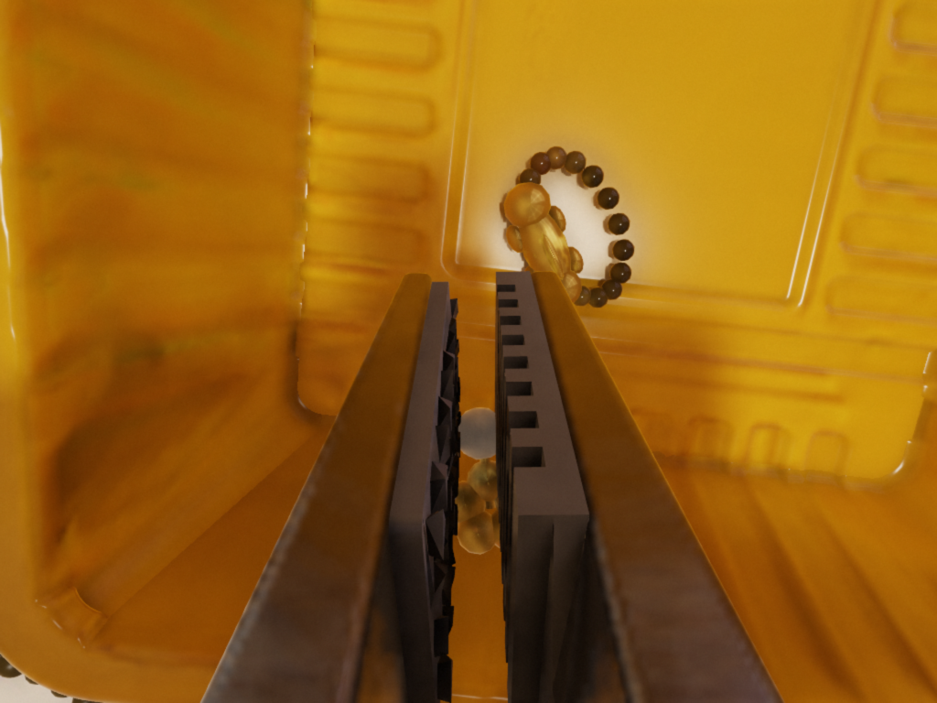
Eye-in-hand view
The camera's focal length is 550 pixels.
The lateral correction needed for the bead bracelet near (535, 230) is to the right.
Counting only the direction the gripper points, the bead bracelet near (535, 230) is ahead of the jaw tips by 6.0cm.
